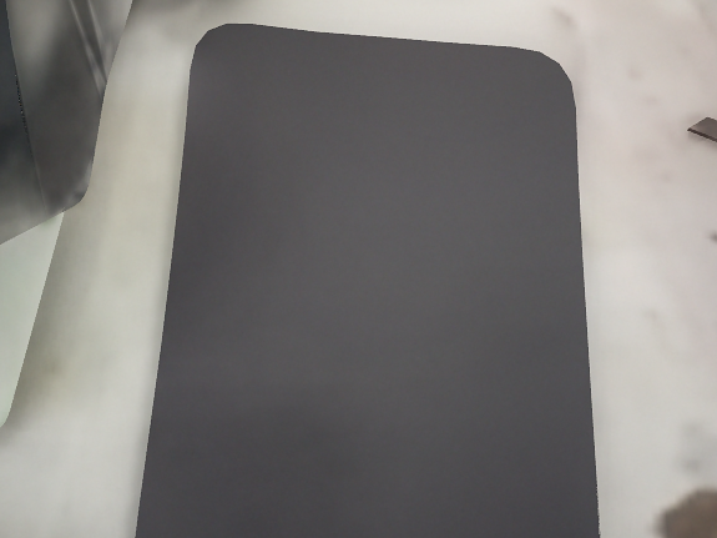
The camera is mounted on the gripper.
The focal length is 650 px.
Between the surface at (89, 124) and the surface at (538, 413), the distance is eight centimetres.
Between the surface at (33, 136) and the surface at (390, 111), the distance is seven centimetres.
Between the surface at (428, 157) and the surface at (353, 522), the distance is seven centimetres.
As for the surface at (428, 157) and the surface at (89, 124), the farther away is the surface at (428, 157).
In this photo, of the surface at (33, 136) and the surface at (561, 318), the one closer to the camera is the surface at (33, 136).
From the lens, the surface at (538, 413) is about eleven centimetres away.
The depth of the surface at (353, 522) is eleven centimetres.
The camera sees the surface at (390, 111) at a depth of thirteen centimetres.
